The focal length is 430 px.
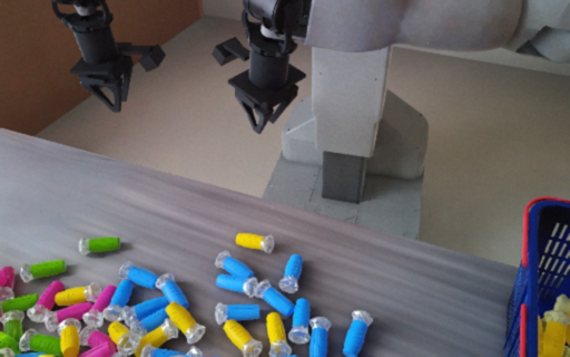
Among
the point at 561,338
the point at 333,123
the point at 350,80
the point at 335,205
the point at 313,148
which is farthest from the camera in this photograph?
the point at 313,148

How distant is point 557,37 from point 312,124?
2.878ft

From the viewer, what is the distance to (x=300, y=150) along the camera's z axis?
1488 mm

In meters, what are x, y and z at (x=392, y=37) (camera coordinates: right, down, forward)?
(0.142, -0.186, 0.571)

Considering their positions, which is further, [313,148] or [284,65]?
[313,148]

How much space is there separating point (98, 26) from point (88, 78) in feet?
0.301

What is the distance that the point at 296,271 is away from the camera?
0.582 meters

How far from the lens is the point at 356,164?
1.266 metres

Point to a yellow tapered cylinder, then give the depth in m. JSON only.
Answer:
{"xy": [554, 324], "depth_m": 0.487}

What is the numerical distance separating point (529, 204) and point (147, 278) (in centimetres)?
47.8

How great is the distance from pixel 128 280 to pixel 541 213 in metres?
0.516

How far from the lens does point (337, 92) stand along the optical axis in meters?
1.099

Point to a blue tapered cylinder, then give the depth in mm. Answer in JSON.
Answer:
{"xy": [252, 311], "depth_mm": 543}

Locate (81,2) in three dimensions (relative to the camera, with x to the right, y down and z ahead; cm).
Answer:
(-30.4, -26.2, 64.9)

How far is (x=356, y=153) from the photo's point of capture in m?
1.216

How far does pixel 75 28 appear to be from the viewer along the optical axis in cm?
67.7

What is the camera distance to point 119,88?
737 millimetres

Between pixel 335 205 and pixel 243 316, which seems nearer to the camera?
pixel 243 316

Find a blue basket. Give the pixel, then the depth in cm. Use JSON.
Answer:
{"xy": [518, 339], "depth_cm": 44.2}

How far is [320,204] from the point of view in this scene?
1373 mm
